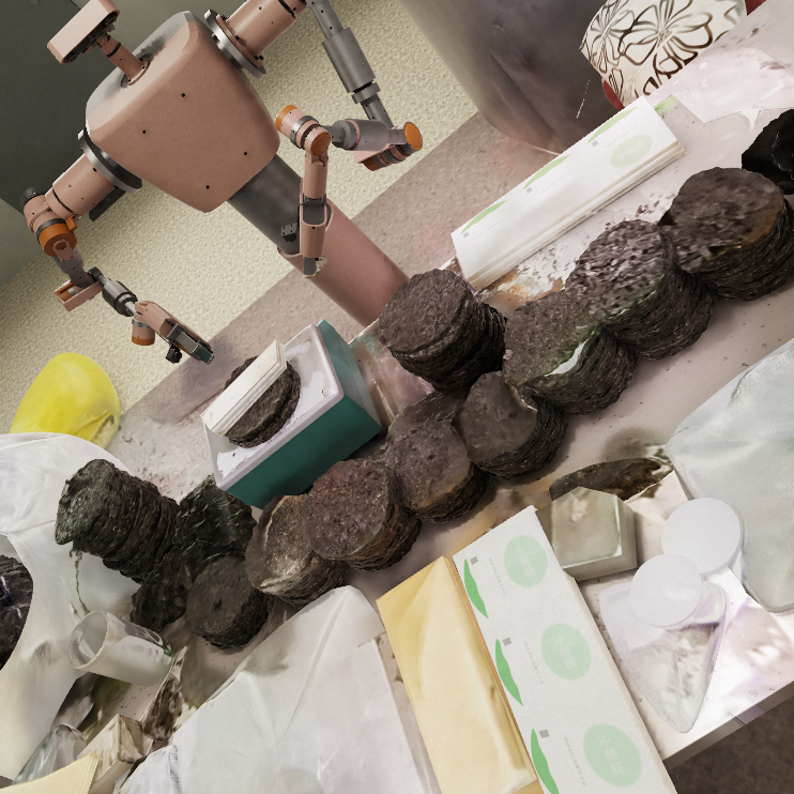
Input: Measured side to side, is the translucent container at (91, 637) larger than 0.27 ft? Write 1 for yes and 0 for no.
Output: 1
Input: Along the viewing direction, how far away is the translucent container at (91, 637)?
Output: approx. 7.0 ft
Input: How long is the translucent container at (91, 637), measured along its longest visible side?
Output: approx. 0.7 ft
